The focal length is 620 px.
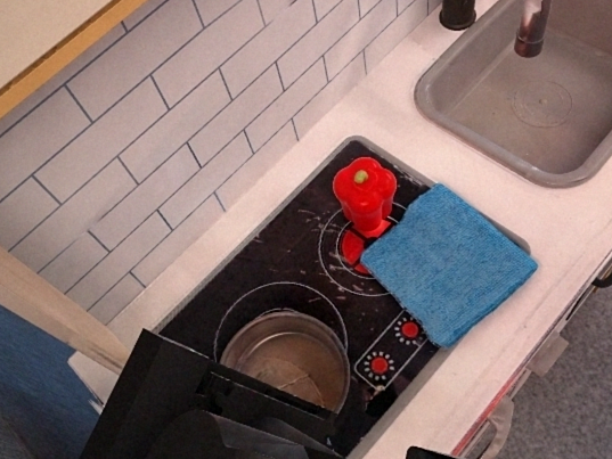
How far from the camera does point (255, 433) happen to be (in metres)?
0.231

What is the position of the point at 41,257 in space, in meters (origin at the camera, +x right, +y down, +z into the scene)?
(-0.183, 0.020, 0.427)

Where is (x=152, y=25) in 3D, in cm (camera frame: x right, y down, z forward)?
(-9.6, -12.7, 38.3)

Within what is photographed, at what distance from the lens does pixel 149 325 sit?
1.722 feet

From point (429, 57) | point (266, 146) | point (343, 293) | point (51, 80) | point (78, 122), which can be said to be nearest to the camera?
point (51, 80)

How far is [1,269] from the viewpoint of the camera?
340 millimetres

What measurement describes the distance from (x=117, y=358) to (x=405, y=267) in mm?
230

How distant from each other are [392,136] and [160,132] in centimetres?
23.0

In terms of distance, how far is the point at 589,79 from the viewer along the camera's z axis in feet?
2.131

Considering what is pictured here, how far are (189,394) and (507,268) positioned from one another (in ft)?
0.996

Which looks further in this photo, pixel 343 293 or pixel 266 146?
pixel 266 146

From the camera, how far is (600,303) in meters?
1.116

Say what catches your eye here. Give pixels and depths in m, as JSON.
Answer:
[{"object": "blue towel", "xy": [478, 262], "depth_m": 0.495}, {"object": "red pepper", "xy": [360, 206], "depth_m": 0.482}]

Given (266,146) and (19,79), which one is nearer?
(19,79)

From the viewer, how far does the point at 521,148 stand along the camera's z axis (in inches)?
24.54

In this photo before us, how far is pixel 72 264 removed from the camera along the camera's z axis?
0.454 meters

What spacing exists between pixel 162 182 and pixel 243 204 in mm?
106

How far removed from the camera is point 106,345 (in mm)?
434
